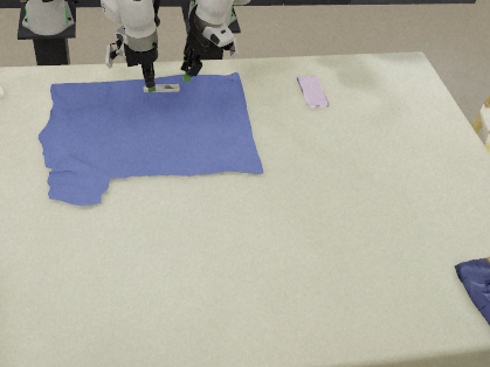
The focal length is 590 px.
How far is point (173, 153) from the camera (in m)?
1.791
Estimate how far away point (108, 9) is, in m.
1.640
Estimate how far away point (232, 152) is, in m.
1.810
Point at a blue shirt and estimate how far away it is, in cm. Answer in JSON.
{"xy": [95, 150], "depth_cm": 177.7}
